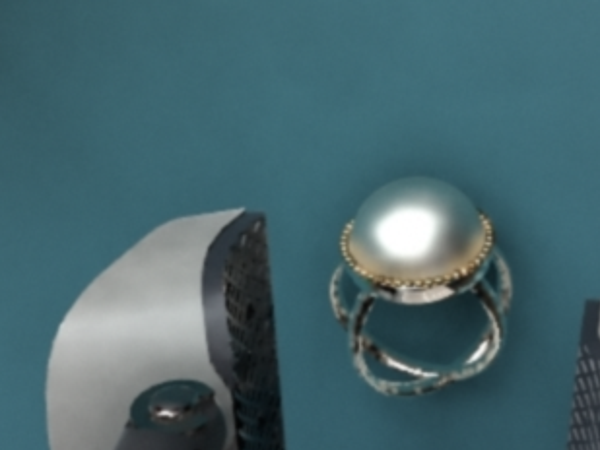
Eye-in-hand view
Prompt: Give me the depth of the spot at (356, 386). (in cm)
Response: Roughly 19 cm.

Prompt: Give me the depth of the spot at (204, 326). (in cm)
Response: Roughly 11 cm.

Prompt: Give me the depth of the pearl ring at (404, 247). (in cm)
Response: Roughly 15 cm.

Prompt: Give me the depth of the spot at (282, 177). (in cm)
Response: Roughly 17 cm.

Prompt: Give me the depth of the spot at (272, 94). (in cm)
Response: Roughly 17 cm.

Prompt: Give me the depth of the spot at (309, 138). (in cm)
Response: Roughly 17 cm.

